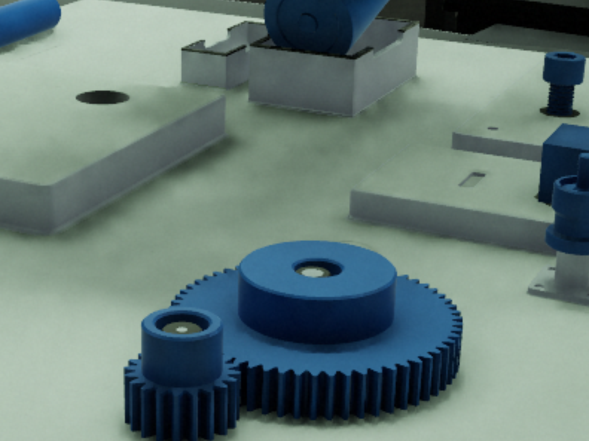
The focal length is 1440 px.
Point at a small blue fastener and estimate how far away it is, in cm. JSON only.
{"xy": [558, 67], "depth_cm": 45.3}
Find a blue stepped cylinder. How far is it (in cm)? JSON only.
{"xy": [580, 221], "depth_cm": 33.6}
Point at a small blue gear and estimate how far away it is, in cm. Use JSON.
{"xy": [177, 368], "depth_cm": 27.0}
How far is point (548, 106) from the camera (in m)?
0.46
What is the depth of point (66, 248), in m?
0.37
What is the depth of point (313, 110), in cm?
49.0
